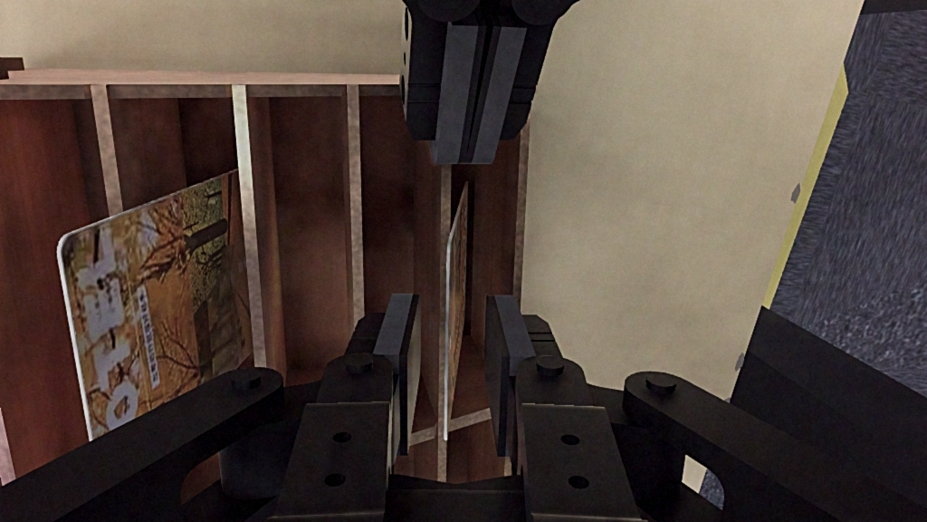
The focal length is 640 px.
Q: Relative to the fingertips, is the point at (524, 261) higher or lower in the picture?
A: higher
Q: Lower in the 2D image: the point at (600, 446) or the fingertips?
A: the point at (600, 446)
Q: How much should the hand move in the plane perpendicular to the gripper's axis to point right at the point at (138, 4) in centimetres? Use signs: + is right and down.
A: [-10.7, -8.3]
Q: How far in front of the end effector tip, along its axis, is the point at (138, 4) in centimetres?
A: 9.8
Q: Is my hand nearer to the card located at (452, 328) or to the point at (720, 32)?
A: card located at (452, 328)
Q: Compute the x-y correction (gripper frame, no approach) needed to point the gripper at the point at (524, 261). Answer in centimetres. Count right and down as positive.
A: [3.2, 1.9]
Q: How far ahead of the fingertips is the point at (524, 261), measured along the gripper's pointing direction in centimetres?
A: 12.6
